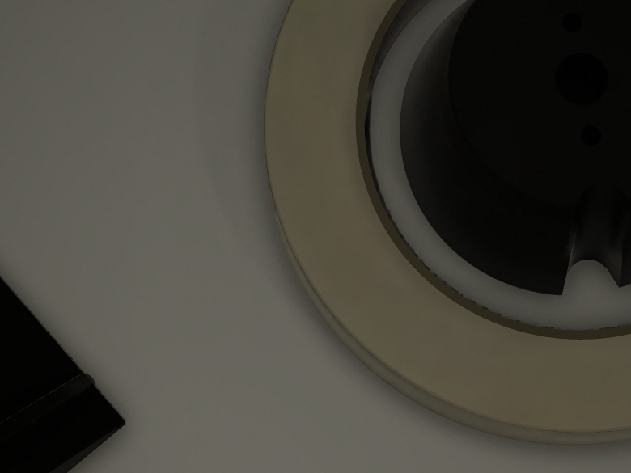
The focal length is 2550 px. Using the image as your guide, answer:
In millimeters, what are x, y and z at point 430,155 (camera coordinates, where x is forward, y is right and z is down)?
(461, 21, -15)

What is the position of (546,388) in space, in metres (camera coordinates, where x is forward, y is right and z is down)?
(0.452, 0.041, 0.027)

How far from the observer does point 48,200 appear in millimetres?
480

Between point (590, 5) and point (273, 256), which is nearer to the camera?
point (590, 5)

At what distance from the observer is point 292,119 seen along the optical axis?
463 mm

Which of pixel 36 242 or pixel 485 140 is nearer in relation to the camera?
pixel 485 140

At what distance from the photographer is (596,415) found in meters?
0.451

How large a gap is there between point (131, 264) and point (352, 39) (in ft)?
0.194

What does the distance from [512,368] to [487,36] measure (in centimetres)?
5.9

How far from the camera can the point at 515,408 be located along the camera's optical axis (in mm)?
452

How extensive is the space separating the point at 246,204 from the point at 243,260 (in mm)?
11

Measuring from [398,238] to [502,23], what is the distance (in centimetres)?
4.3

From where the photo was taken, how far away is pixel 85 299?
0.475 m

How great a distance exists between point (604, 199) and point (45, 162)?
10.7cm

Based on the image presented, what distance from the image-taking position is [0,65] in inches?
19.11

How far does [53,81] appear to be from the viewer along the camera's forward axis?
48.5cm

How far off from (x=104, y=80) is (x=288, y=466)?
0.267 feet

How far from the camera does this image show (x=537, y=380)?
17.82 inches

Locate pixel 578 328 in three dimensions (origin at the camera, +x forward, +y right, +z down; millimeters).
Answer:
(473, 49, 17)

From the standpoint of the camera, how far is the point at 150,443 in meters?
0.470
